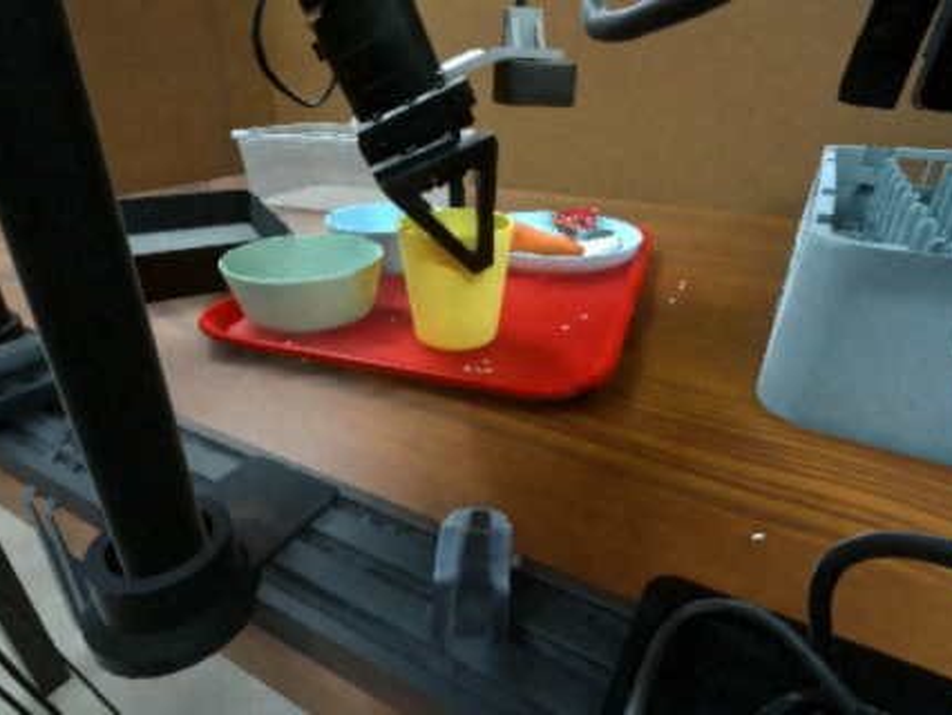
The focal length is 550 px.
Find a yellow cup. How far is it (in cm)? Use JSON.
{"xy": [434, 298], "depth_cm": 35.5}
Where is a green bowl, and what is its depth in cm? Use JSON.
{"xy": [302, 293], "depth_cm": 37.6}
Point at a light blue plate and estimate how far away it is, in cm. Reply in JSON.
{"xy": [633, 237], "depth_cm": 58.8}
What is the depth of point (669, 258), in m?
0.595
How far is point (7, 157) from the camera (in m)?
0.118
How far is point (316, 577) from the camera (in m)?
0.193
